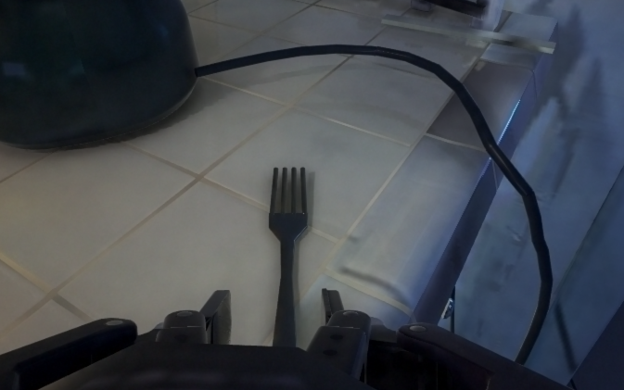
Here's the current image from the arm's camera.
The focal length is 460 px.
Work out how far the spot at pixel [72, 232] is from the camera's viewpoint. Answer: 255 mm
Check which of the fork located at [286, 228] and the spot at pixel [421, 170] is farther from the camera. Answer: the spot at pixel [421, 170]
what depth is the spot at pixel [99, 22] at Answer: 279 mm
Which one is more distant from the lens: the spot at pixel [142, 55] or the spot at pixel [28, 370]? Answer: the spot at pixel [142, 55]
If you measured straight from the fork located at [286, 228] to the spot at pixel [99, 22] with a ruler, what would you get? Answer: 174 mm
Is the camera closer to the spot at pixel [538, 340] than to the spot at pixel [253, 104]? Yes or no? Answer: no
